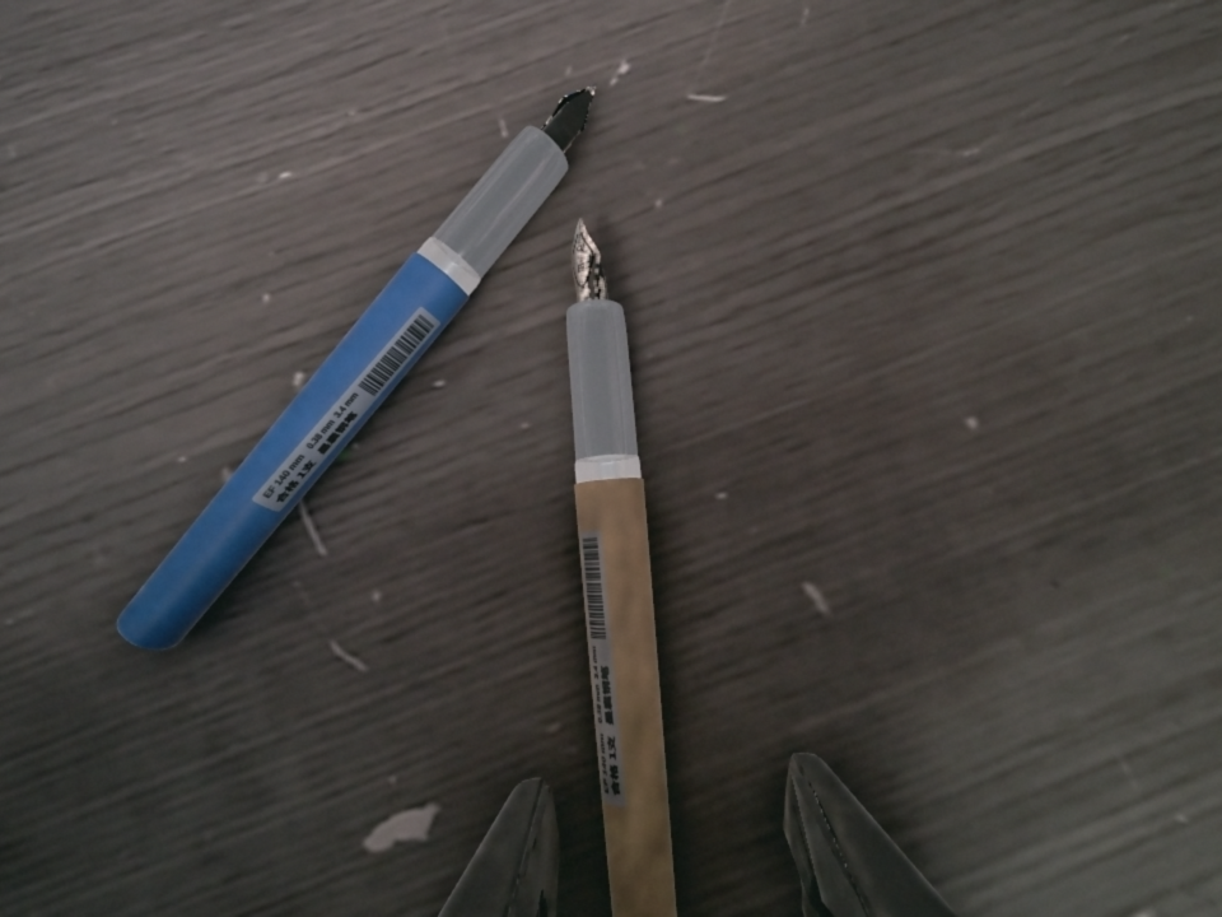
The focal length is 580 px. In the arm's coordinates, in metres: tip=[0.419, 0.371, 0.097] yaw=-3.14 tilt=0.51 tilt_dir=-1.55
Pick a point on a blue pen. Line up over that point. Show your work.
Blue pen: pixel (330, 424)
Going straight down, the gripper lands at: (667, 789)
Error right in the image ≈ -0.053 m
Error up in the image ≈ 0.066 m
Image right, in the arm's axes = (cos(yaw), sin(yaw)) = (cos(-3.14), sin(-3.14)) = (-1.000, -0.002)
Image up, in the arm's axes = (-sin(yaw), cos(yaw)) = (0.002, -1.000)
Move = error right · image right + error up · image up = -0.053 · (-1.000, -0.002) + 0.066 · (0.002, -1.000) = (0.053, -0.066) m
Goal = tip + move = (0.419, 0.371) + (0.053, -0.066) = (0.472, 0.305) m
Distance to move = √(0.053² + (-0.066)²) = 0.085 m
Lined up to begin with (within 0.02 m)? 0.085 ≥ 0.02, so no
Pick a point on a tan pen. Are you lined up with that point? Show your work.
Tan pen: pixel (625, 541)
Going straight down, the gripper lands at: (667, 789)
Error right in the image ≈ -0.004 m
Error up in the image ≈ 0.043 m
Image right, in the arm's axes = (cos(yaw), sin(yaw)) = (cos(-3.14), sin(-3.14)) = (-1.000, -0.002)
Image up, in the arm's axes = (-sin(yaw), cos(yaw)) = (0.002, -1.000)
Move = error right · image right + error up · image up = -0.004 · (-1.000, -0.002) + 0.043 · (0.002, -1.000) = (0.004, -0.043) m
Goal = tip + move = (0.419, 0.371) + (0.004, -0.043) = (0.423, 0.328) m
Distance to move = √(0.004² + (-0.043)²) = 0.043 m
Lined up (within 0.02 m)? 0.043 ≥ 0.02, so no
